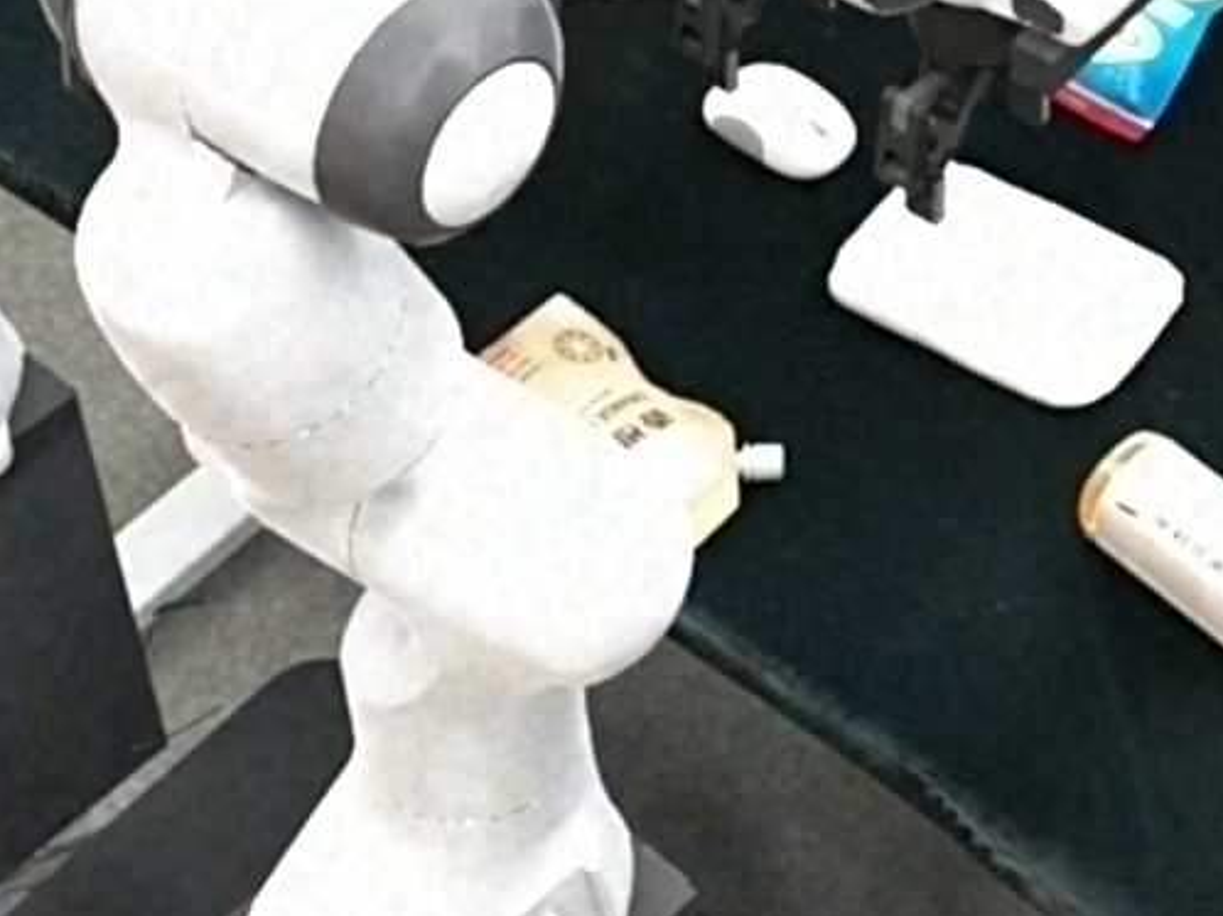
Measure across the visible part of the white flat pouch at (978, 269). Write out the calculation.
Physical size ≈ 19.2 cm
Edge pixels: (870, 216), (1141, 351)
Size in the image = √((1141 - 870)² + (351 - 216)²) = 303 px
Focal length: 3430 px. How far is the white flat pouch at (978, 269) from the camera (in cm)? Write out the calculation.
Depth = focal length × physical size / size in the image = 3430 × 19.2 / 303 = 217.3 cm
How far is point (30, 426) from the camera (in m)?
1.966
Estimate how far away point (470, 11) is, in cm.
123.0
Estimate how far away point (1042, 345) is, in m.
2.031
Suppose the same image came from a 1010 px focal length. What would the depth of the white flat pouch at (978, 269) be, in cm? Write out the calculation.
Depth = focal length × physical size / size in the image = 1010 × 19.2 / 303 = 64.0 cm
